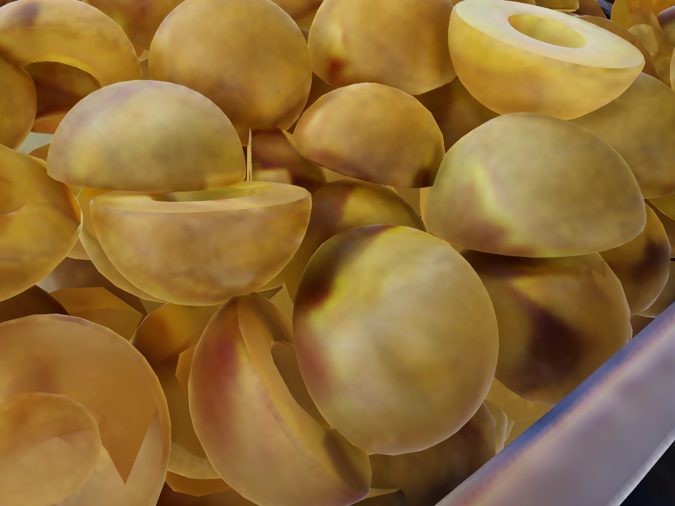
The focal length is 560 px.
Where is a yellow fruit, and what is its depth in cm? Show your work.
Pixel: (160, 138)
Opposite edges: (53, 135), (238, 135)
Apparent span = 238 - 53 = 185 px
True span ~ 5.5 cm
Depth = focal length * true span / apparent span = 560 * 5.5 / 185 = 16.6 cm
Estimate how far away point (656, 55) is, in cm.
31.6
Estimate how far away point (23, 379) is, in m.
0.137
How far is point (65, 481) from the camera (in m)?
0.139
